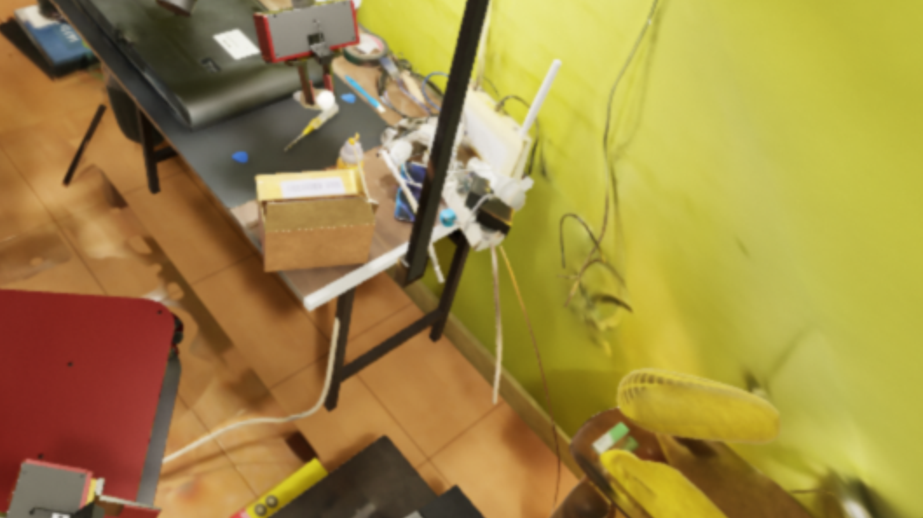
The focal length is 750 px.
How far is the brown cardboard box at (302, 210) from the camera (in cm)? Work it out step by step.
Actual span ≈ 20.2 cm
Edge pixels: (258, 216), (378, 202)
Span in the image = √((378 - 258)² + (216 - 202)²) = 121 px
Distance from the camera = focal length · actual span / span in the image = 750 · 20.2 / 121 = 125.2 cm
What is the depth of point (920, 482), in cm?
121.1
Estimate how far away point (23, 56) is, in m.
2.497
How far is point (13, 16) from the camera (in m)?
2.612
